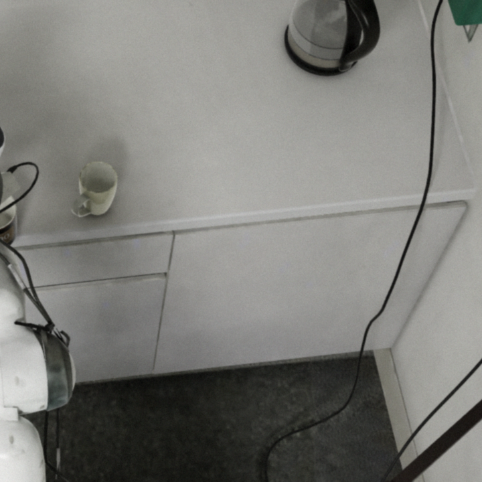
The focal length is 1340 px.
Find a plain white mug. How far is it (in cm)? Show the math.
Location: (101, 182)
Edge pixels: (79, 186), (114, 195)
Span in the image = √((114 - 79)² + (195 - 186)²) = 36 px
Physical span ≈ 6.8 cm
Depth = focal length · physical span / span in the image = 1340 · 6.8 / 36 = 253.1 cm
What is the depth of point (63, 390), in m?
1.876
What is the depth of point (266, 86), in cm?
272.5
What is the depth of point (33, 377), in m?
1.857
